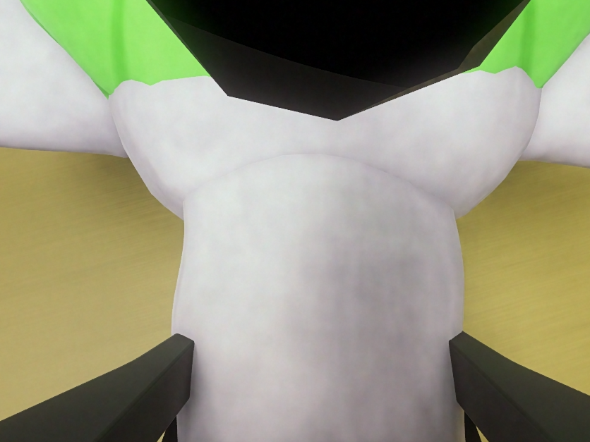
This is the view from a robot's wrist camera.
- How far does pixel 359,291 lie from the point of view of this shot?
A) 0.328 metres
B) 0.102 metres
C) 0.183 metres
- B
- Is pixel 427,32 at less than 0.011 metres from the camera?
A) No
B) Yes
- A
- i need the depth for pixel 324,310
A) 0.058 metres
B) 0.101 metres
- B
